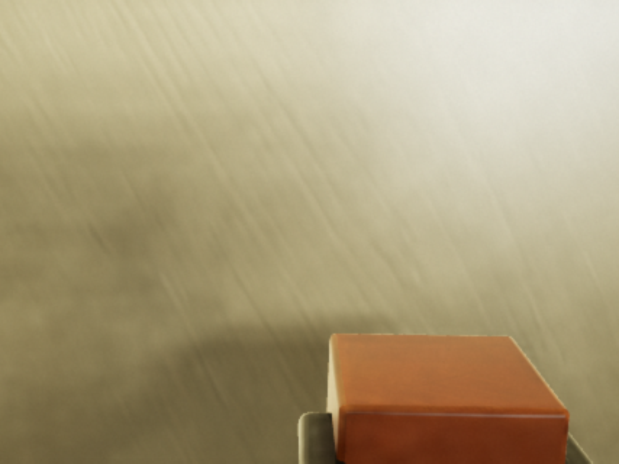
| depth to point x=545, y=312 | 232 millimeters |
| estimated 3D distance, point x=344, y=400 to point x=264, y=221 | 91 millimeters |
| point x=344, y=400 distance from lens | 143 millimeters |
